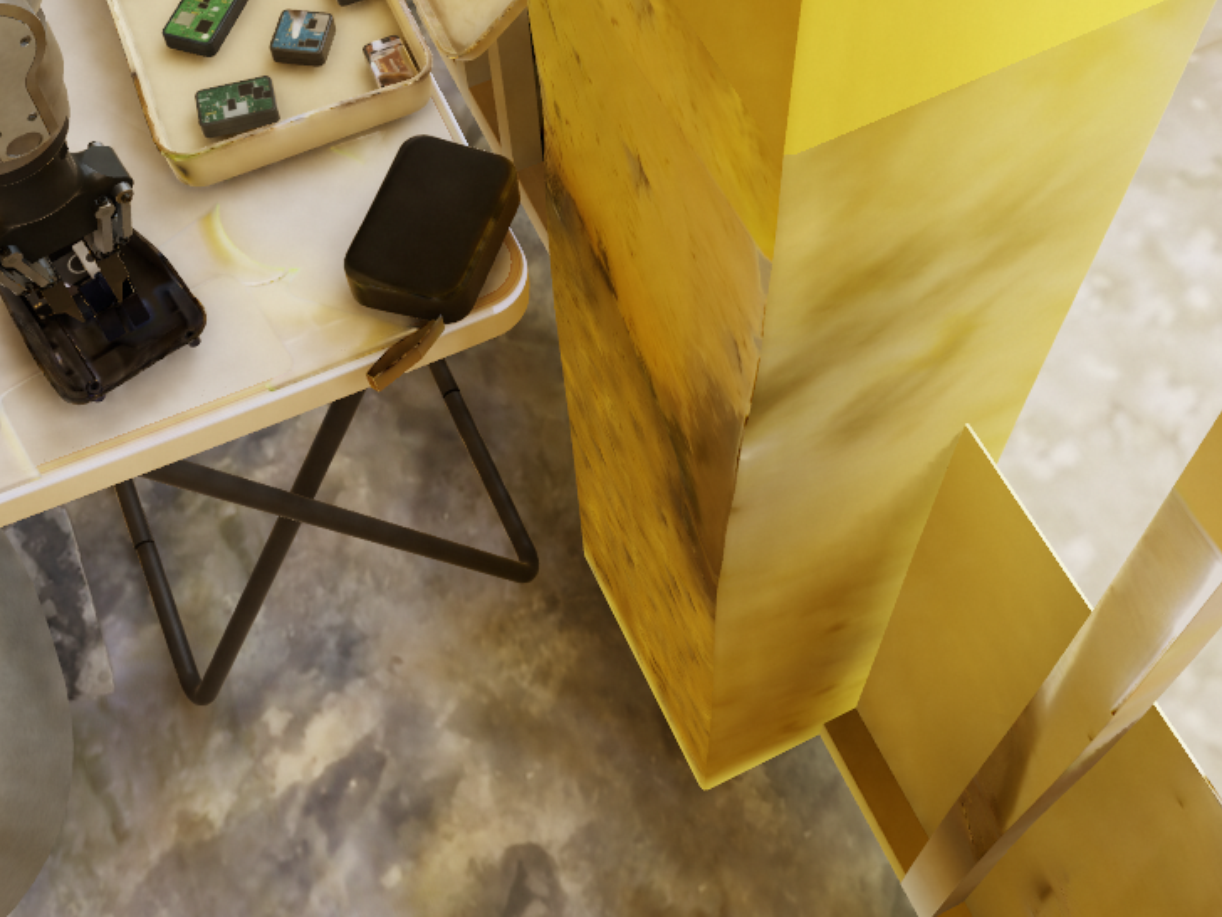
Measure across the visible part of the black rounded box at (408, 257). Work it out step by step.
True size ≈ 8.6 cm
Edges: (357, 231), (479, 293)
Size in the image = √((479 - 357)² + (293 - 231)²) = 137 px
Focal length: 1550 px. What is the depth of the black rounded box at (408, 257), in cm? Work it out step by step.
Distance from the camera = focal length · true size / size in the image = 1550 · 8.6 / 137 = 97.3 cm
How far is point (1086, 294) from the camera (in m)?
2.088
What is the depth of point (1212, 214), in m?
2.148
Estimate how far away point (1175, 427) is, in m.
1.982
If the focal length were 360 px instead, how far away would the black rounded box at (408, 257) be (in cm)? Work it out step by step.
Distance from the camera = focal length · true size / size in the image = 360 · 8.6 / 137 = 22.6 cm
